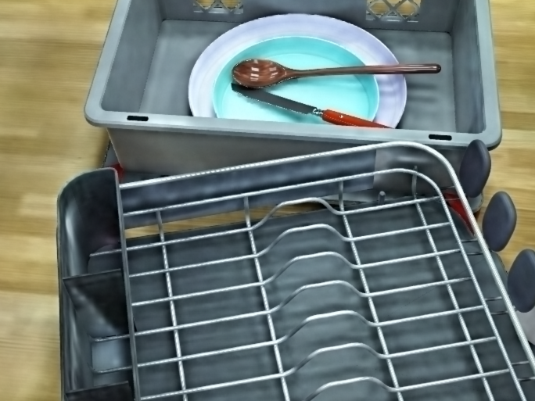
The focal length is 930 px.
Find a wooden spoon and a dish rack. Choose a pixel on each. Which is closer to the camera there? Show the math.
Wooden spoon: at (250, 75), depth: about 107.9 cm
Dish rack: at (88, 227), depth: about 85.9 cm
Compare the depths: 85.9 < 107.9
Closer: dish rack
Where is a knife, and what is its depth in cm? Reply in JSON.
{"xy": [334, 119], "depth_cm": 99.7}
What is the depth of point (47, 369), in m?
0.86
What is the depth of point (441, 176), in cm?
91.5
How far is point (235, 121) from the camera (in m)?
0.89
